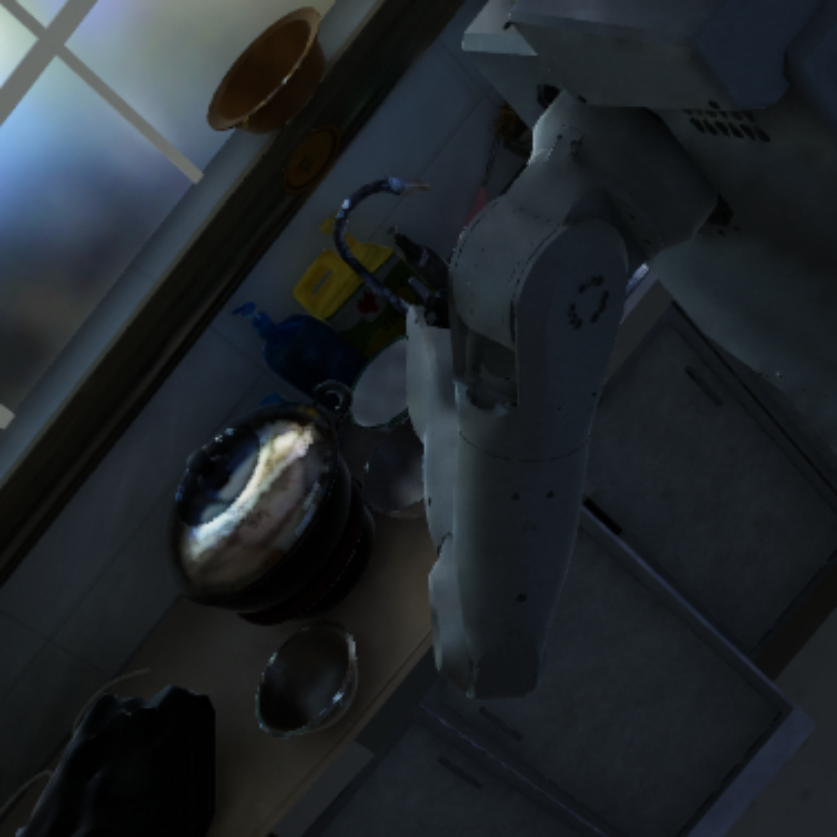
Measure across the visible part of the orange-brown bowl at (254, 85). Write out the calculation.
Physical size: about 20.4 cm
Edges: (222, 130), (317, 35)
Size in the image = sqrt((317 - 222)^2 + (130 - 35)^2) = 134 px
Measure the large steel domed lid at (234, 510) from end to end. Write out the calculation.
Physical size: about 33.7 cm
Edges: (168, 577), (328, 417)
Size in the image = sqrt((328 - 168)^2 + (577 - 417)^2) = 226 px
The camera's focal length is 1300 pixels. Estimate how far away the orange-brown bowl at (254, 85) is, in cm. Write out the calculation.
Depth = focal length * physical size / size in the image = 1300 * 20.4 / 134 = 197.9 cm
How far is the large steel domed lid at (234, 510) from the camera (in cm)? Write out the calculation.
Depth = focal length * physical size / size in the image = 1300 * 33.7 / 226 = 193.8 cm
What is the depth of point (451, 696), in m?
1.863
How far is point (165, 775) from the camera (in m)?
1.880
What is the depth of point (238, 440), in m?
1.937
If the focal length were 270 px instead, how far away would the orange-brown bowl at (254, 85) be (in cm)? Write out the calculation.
Depth = focal length * physical size / size in the image = 270 * 20.4 / 134 = 41.1 cm
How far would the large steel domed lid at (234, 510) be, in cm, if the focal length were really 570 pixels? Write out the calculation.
Depth = focal length * physical size / size in the image = 570 * 33.7 / 226 = 85.0 cm
